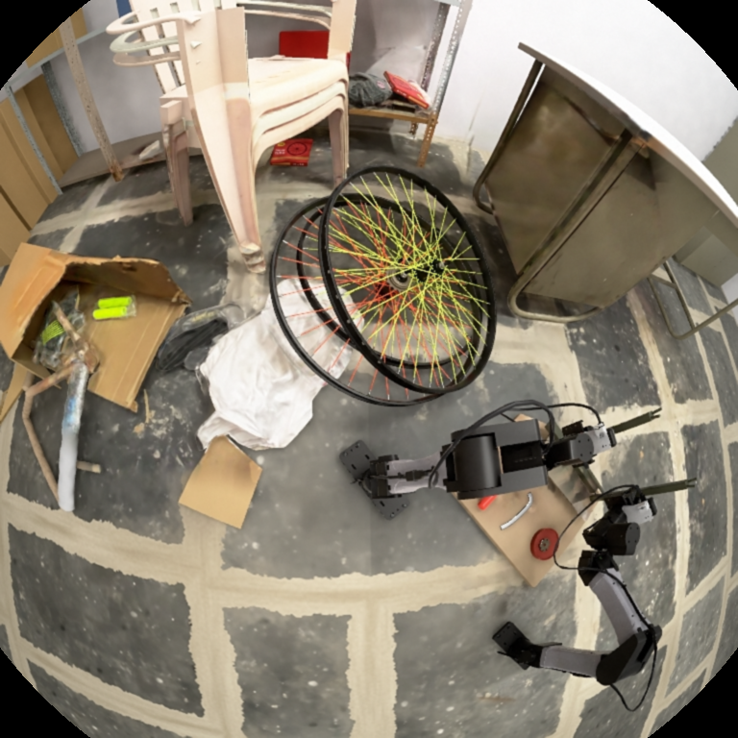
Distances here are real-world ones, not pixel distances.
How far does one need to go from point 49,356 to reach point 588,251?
1.606 meters

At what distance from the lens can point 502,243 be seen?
1114mm

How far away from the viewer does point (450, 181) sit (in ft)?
4.047

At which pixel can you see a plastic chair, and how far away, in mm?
[227,96], 435 mm

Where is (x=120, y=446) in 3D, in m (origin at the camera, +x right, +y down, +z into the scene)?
(-0.675, 0.210, 0.664)

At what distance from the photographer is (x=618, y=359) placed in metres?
0.996

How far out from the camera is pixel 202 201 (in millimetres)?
1016

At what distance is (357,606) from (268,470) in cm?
40.1

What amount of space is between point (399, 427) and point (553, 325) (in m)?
0.682

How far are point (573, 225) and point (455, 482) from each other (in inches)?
24.07

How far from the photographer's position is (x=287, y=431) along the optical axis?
69.6 centimetres

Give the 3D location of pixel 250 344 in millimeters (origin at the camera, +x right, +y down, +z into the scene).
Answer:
(-278, -57, 711)

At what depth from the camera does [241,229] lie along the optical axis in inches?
29.86

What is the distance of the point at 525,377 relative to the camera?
90.0cm

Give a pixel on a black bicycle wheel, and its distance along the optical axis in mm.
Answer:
(422, 279), 743 mm

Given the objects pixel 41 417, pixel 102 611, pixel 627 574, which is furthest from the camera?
pixel 627 574

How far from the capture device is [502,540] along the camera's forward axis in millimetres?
688

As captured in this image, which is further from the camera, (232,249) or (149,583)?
(232,249)

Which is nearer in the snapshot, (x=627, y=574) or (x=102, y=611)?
(x=102, y=611)

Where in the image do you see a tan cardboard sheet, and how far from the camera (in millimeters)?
[210,481], 675 millimeters
